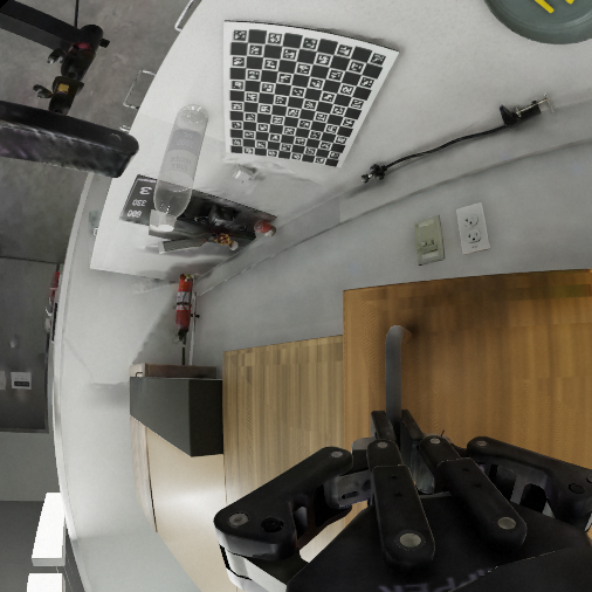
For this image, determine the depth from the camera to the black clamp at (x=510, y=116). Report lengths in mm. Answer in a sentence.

The depth of the black clamp at (x=510, y=116) is 518 millimetres.

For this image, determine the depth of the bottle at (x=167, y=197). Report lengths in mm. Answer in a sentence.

The depth of the bottle at (x=167, y=197) is 542 millimetres.

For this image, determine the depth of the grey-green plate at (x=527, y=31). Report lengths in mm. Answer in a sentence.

The depth of the grey-green plate at (x=527, y=31) is 317 millimetres.

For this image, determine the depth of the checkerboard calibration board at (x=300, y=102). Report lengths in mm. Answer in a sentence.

The depth of the checkerboard calibration board at (x=300, y=102) is 595 millimetres.

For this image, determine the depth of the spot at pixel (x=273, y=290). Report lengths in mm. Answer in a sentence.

The depth of the spot at pixel (x=273, y=290) is 1193 millimetres.

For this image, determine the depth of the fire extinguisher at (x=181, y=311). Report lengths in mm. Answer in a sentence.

The depth of the fire extinguisher at (x=181, y=311) is 1662 millimetres.

